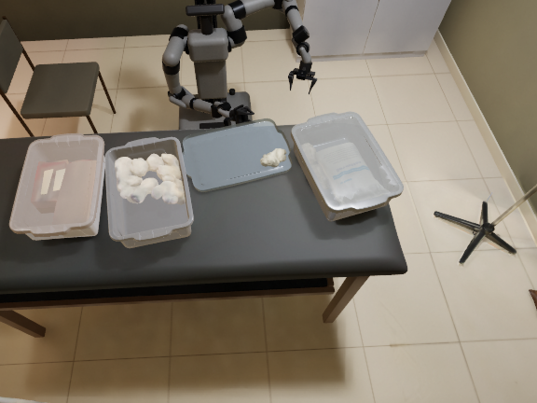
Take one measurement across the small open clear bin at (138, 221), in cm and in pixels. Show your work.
True size ≈ 27.6 cm
Opposite edges: (106, 198), (188, 184)
Apparent size = √((188 − 106)² + (198 − 184)²) = 83 px
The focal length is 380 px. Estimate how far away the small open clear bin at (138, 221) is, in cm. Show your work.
Depth = focal length × true size ÷ apparent size = 380 × 27.6 ÷ 83 = 126.4 cm
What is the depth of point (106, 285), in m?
1.30
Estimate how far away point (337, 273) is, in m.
1.30
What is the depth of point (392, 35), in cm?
280.9
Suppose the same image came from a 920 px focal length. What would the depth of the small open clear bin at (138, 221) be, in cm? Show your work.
Depth = focal length × true size ÷ apparent size = 920 × 27.6 ÷ 83 = 305.9 cm
